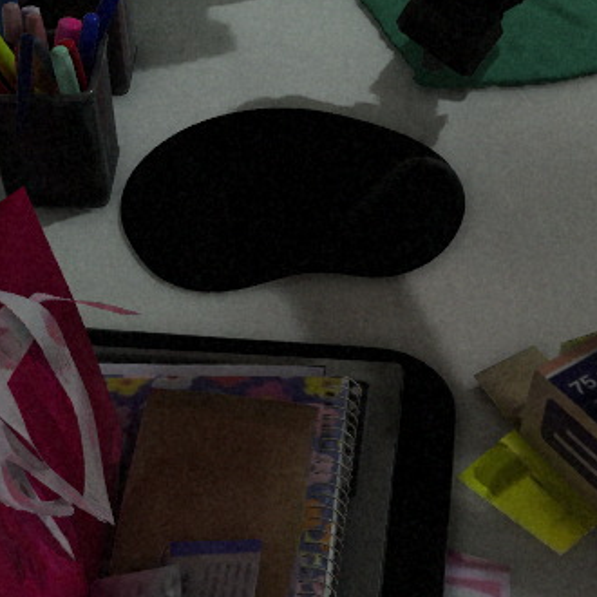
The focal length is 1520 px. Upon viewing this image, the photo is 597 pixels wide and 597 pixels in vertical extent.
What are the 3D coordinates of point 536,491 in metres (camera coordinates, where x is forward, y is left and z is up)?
(0.833, -0.130, -0.105)

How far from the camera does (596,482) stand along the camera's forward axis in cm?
81.2

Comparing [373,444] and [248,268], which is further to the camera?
[248,268]

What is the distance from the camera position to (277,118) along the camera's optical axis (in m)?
1.09

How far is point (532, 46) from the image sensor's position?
44.69 inches

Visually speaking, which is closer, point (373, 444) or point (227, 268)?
point (373, 444)

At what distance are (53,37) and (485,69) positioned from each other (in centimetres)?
31.9

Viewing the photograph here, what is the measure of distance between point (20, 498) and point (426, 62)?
1.778ft

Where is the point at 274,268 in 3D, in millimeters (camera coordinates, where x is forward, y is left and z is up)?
(973, 16, 19)

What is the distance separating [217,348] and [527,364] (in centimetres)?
18.5

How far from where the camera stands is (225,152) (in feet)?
3.49

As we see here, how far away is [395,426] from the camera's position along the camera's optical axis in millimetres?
843

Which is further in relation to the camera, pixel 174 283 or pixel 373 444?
pixel 174 283

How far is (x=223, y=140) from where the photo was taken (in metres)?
1.07

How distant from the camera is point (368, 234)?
0.98 m

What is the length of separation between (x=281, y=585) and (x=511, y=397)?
213 millimetres

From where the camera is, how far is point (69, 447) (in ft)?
2.43
